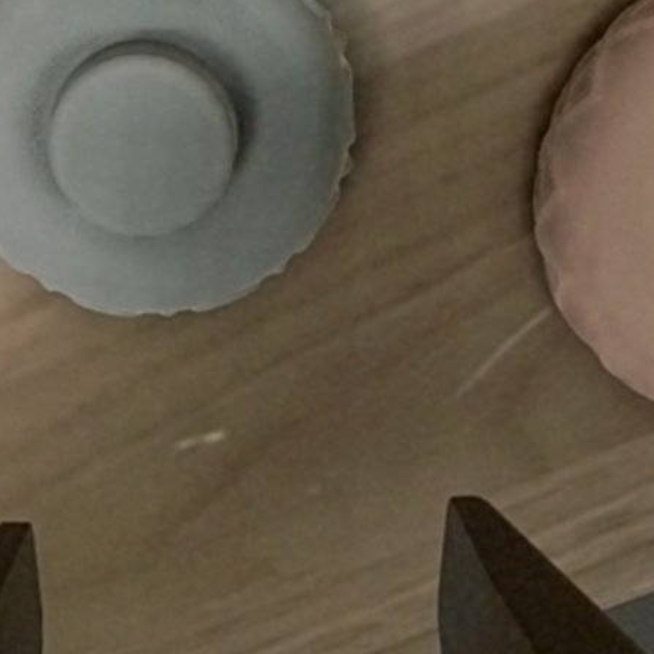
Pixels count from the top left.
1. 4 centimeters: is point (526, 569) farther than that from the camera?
Yes.
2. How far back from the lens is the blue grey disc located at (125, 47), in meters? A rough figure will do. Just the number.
0.17
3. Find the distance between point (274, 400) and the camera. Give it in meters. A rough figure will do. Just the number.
0.21
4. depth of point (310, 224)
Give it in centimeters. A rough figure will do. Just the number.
18
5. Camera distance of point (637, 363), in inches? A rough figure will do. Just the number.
8
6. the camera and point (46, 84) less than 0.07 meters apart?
No.
